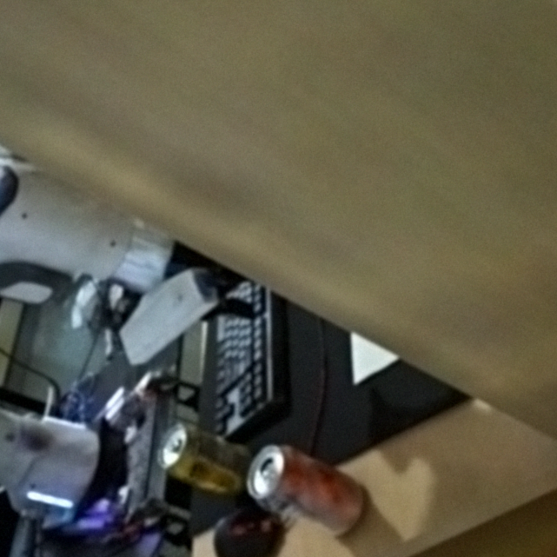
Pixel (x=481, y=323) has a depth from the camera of 54.2 centimetres.
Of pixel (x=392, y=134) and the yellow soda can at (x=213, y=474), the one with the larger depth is the yellow soda can at (x=213, y=474).
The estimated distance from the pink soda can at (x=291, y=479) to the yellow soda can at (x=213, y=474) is 22.3 centimetres.
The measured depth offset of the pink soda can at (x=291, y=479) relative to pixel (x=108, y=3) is 43.3 centimetres.
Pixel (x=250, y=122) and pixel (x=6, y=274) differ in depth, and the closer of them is pixel (x=250, y=122).
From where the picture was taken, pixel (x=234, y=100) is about 39.7 centimetres away.
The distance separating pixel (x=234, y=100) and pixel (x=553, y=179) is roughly 19.1 centimetres.
